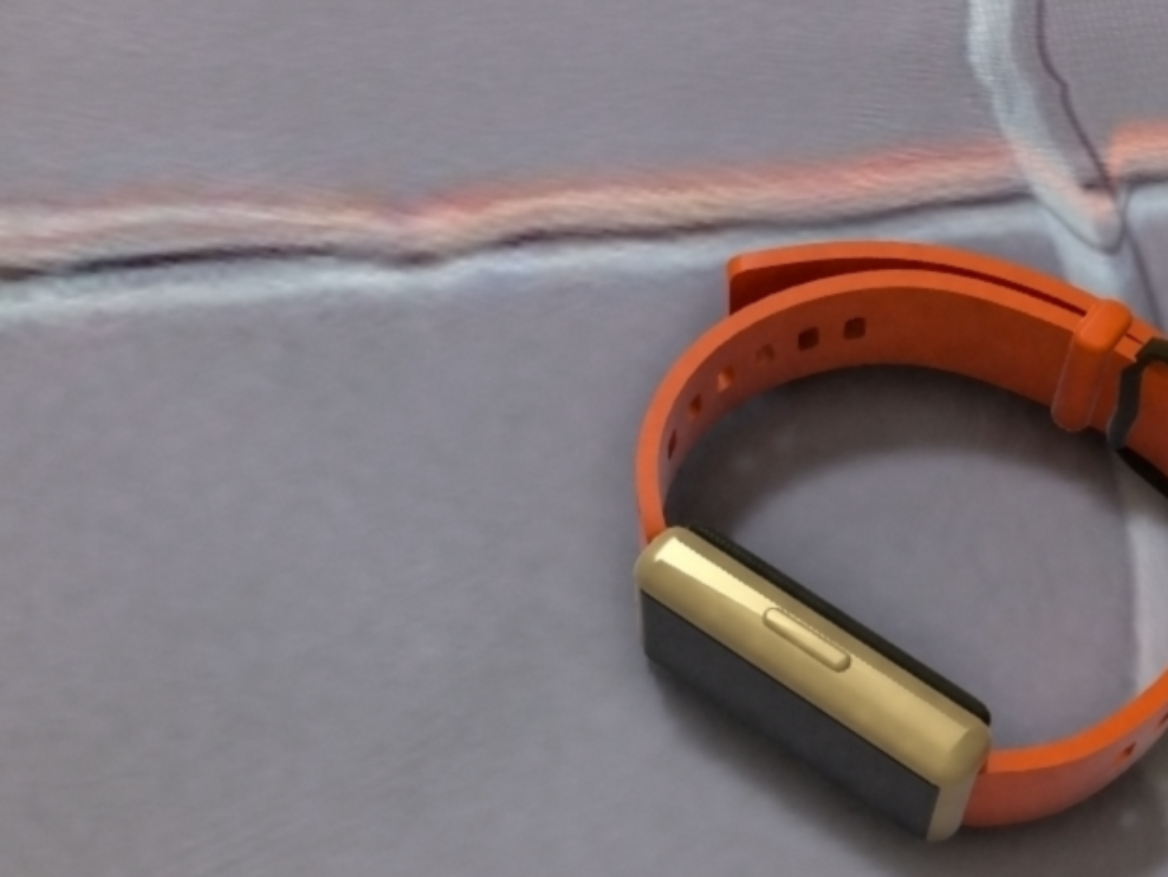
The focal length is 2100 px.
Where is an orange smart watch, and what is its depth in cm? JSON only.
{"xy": [918, 775], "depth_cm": 22.2}
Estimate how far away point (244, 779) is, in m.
0.25
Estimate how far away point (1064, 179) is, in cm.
27.7
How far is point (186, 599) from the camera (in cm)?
25.7
